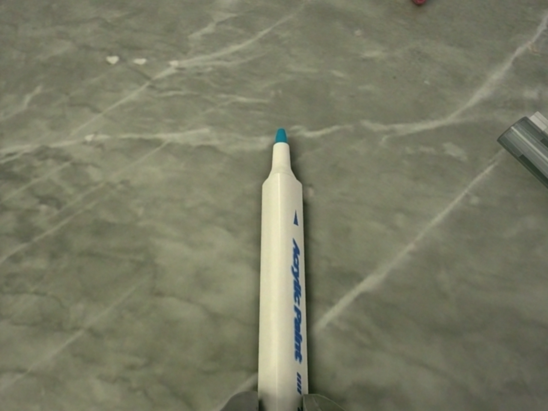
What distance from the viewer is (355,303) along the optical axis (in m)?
0.117

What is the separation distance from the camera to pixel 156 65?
153mm

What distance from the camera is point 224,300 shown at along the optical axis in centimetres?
11.8

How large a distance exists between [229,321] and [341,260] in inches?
1.52

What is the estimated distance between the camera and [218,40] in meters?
0.158

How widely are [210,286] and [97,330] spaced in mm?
34

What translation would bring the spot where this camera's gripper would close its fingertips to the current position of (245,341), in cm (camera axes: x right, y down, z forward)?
(-1.0, -0.5, 1.7)

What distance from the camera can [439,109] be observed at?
0.145 metres

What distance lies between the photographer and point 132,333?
0.114 metres

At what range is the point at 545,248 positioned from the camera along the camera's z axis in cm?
12.4

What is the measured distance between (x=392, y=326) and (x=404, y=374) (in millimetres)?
13

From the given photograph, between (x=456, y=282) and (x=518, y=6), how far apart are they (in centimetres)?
12.5

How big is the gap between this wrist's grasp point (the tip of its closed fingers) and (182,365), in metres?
0.031

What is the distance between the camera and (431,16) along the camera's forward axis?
16.3 cm

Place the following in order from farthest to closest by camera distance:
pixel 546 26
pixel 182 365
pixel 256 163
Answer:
1. pixel 546 26
2. pixel 256 163
3. pixel 182 365

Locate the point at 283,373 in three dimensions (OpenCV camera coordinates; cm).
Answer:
(0.2, 4.2, 9.8)

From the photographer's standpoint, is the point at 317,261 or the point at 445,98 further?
the point at 445,98

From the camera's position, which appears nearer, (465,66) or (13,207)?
(13,207)

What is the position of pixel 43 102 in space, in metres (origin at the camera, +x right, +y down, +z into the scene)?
(-0.085, -0.038, 0.146)

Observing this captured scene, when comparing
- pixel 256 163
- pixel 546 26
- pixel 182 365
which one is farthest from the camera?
pixel 546 26

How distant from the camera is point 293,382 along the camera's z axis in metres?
0.098

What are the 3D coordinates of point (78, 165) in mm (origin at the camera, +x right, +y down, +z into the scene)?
(-67, -14, 136)

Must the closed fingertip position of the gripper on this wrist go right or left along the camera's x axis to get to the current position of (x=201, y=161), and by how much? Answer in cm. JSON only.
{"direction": "left", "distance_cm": 2.7}

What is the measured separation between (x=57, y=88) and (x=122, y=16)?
0.042 m
